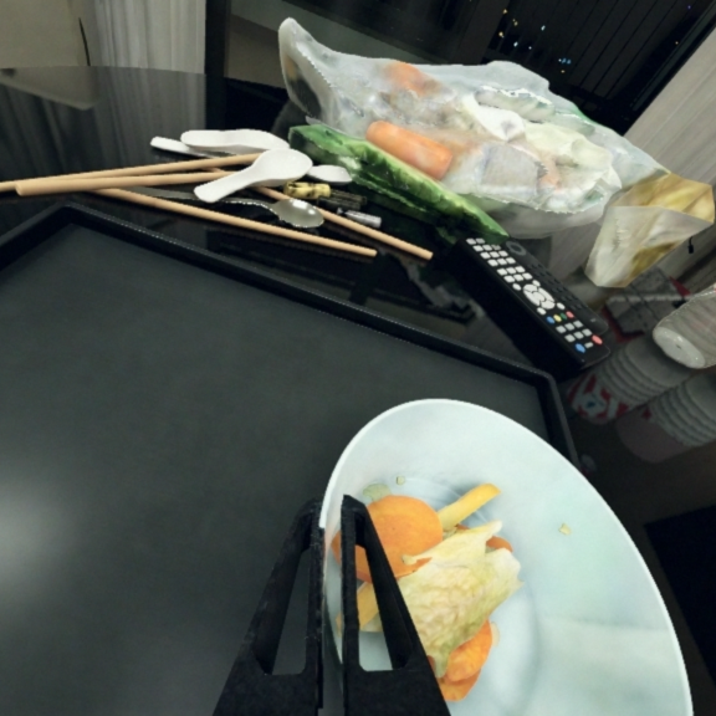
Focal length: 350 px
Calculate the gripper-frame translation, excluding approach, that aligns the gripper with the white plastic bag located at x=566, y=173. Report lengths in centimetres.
23.6 cm to the right, then 16.3 cm up
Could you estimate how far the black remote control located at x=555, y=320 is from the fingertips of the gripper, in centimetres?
28.4 cm
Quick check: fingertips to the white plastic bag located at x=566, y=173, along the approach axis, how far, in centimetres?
29.3 cm
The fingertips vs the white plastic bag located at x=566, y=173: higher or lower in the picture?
lower
